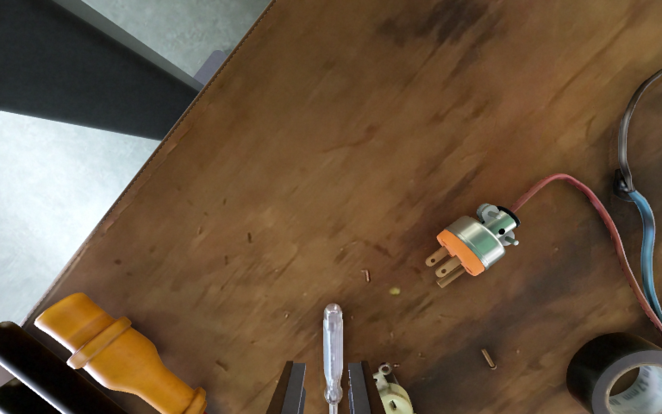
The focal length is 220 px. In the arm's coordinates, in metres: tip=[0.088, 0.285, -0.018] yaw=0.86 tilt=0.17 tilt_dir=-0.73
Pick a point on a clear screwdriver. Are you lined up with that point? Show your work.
Clear screwdriver: pixel (332, 379)
Where the gripper would land: (327, 352)
Offset right in the picture ~ 0.003 m
Offset up in the picture ~ -0.022 m
Picture right, in the arm's axes = (cos(yaw), sin(yaw)) = (cos(0.86), sin(0.86)) = (0.652, 0.758)
Picture up, in the arm's axes = (-sin(yaw), cos(yaw)) = (-0.758, 0.652)
Move = offset right * picture right + offset up * picture up = 0.003 * (0.652, 0.758) + (-0.022) * (-0.758, 0.652) = (0.019, -0.012) m
Target = tip + move = (0.088, 0.285) + (0.019, -0.012) = (0.107, 0.273) m
Distance to move = sqrt(0.019**2 + (-0.012)**2) = 0.022 m
Lined up (within 0.02 m)? 0.022 >= 0.02, so no
